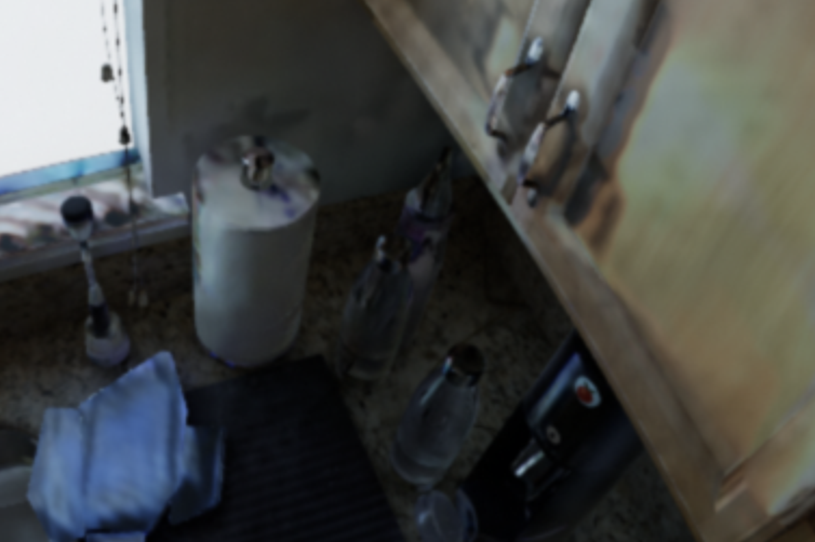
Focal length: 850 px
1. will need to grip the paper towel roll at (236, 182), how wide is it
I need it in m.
about 0.147 metres
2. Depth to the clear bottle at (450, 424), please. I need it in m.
about 0.946 metres
